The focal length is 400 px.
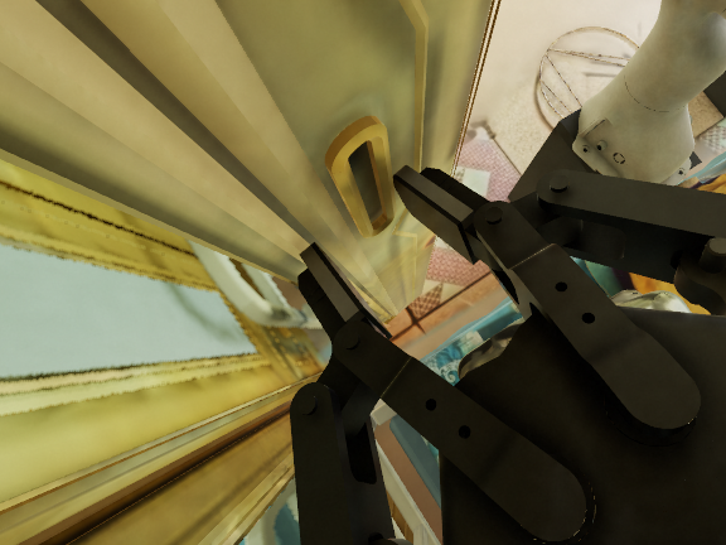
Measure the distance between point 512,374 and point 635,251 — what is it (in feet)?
0.16

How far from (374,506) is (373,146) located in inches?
3.56

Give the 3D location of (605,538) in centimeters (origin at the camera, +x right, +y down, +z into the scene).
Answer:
(4.2, 4.5, 6.5)

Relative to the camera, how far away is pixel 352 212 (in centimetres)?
13.6

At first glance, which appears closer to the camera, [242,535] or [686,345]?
[686,345]

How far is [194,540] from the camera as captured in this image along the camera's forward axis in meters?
0.34

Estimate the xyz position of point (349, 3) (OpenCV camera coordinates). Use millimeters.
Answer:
(-2, -46, 69)

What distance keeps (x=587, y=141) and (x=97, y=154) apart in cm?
81.5

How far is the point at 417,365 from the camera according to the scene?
9.0cm

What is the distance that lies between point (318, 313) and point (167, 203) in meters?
0.06

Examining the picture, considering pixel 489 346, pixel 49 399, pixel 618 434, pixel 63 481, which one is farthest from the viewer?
pixel 489 346

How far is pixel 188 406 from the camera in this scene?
204 millimetres

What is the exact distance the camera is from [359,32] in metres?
0.08

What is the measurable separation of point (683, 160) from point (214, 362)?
79.6 cm

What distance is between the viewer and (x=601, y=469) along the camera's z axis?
0.07 meters

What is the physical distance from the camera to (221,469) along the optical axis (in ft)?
1.40

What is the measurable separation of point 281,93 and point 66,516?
0.936 ft

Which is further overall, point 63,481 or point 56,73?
point 63,481

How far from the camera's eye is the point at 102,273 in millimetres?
64

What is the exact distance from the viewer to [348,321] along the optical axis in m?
0.11

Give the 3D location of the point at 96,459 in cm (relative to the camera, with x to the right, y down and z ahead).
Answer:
(-11.2, 8.0, 18.3)

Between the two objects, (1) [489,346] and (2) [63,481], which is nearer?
(2) [63,481]

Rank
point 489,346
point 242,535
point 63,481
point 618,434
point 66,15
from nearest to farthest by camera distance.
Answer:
point 66,15 < point 618,434 < point 63,481 < point 242,535 < point 489,346
